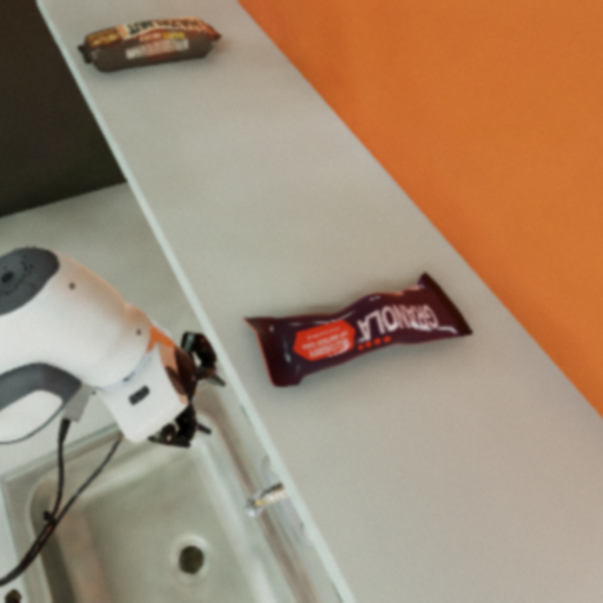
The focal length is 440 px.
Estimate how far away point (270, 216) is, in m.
0.332
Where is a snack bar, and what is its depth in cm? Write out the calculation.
Location: (106, 42)
Edges: (82, 53), (217, 32)
Span in pixels = √((217 - 82)² + (53 - 32)²) = 137 px
Real span ≈ 12.7 cm
Depth = focal length × real span / span in pixels = 440 × 12.7 / 137 = 40.8 cm
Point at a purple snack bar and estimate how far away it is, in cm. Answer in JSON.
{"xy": [424, 302], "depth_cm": 28.4}
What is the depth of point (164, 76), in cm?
40.4
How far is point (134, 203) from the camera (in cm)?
98.3
